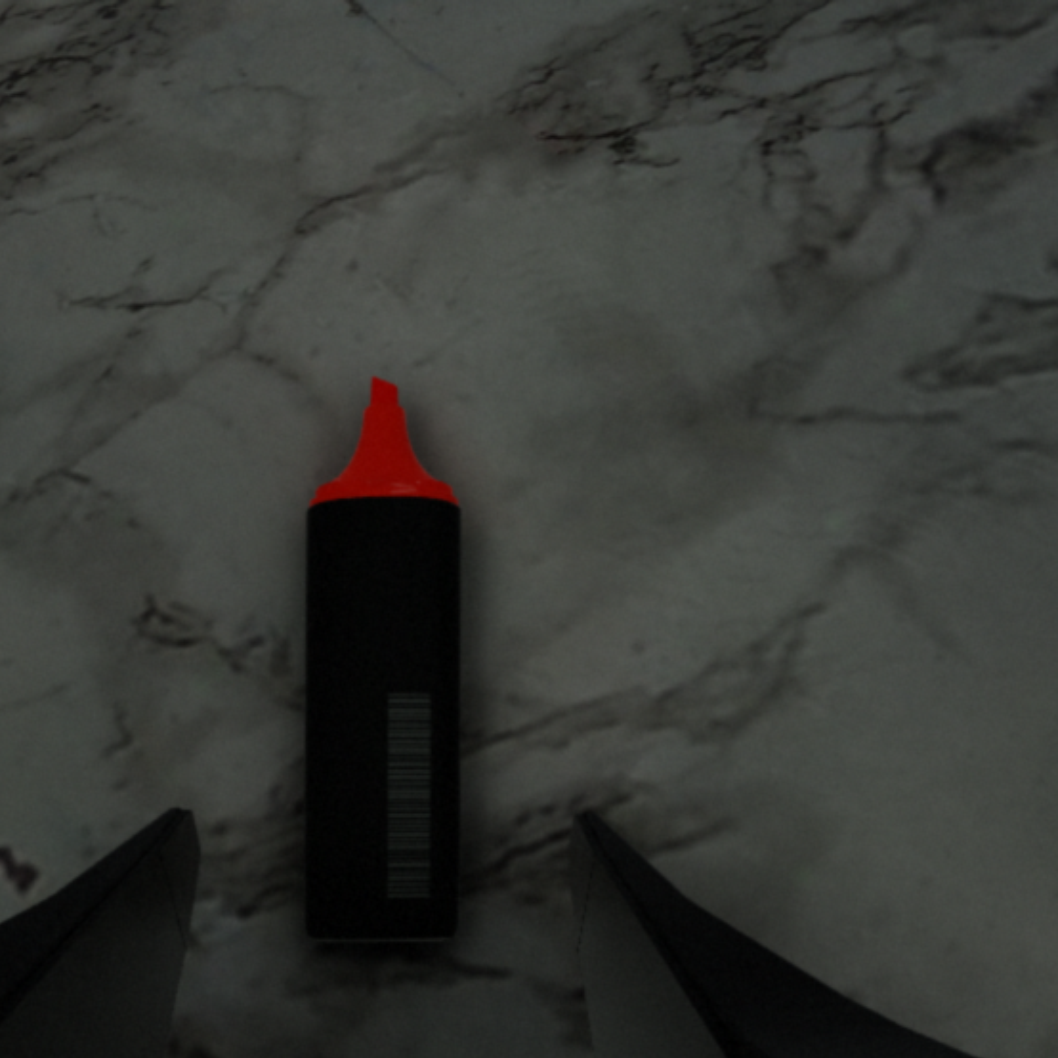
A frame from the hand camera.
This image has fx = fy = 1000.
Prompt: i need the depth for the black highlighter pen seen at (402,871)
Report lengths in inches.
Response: 5.9

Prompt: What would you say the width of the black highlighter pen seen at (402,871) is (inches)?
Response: 1.0

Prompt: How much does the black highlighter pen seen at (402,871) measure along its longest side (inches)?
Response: 3.7

